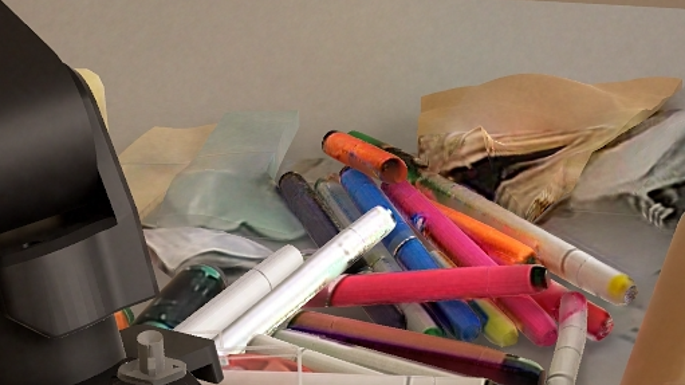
### I'm trying to figure out how much farther back the marker at (x=216, y=307) is than the spot at (x=32, y=39). Any idea?
about 21.4 centimeters

### Estimate the camera's range to the spot at (x=78, y=263).
about 67.4 centimeters

### What's the depth to the spot at (x=70, y=146)?
about 67.7 centimeters

### I'm trying to figure out if the spot at (x=504, y=290) or the spot at (x=11, y=356) is closer to the camera. Which?
the spot at (x=11, y=356)

